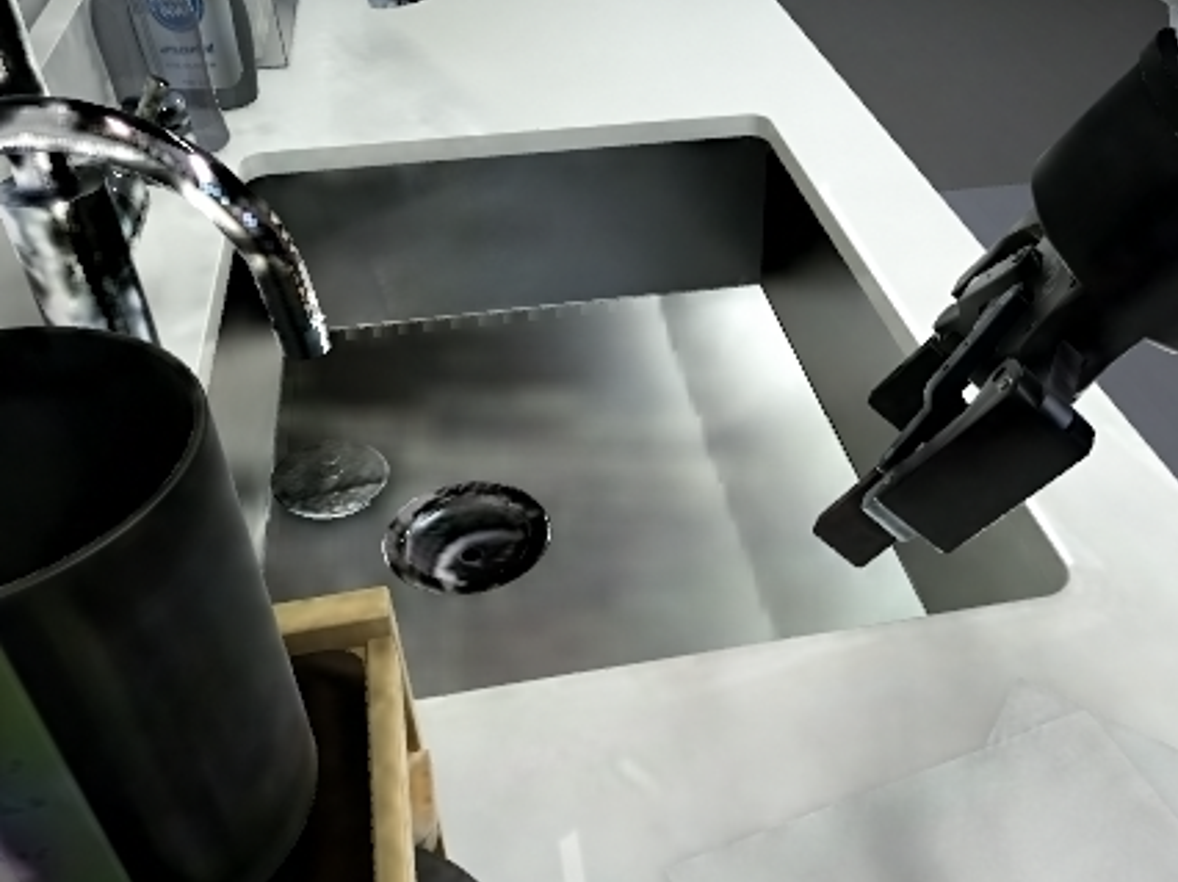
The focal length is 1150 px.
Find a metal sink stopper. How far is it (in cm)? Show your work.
Pixel: (308, 476)
Opposite edges: (270, 478), (386, 478)
Size in the image = 386 - 270 = 116 px
Physical size ≈ 8.0 cm
Distance = focal length × physical size / size in the image = 1150 × 8.0 / 116 = 79.3 cm
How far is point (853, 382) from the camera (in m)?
0.830
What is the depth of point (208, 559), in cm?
16.2
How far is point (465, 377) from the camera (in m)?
0.939
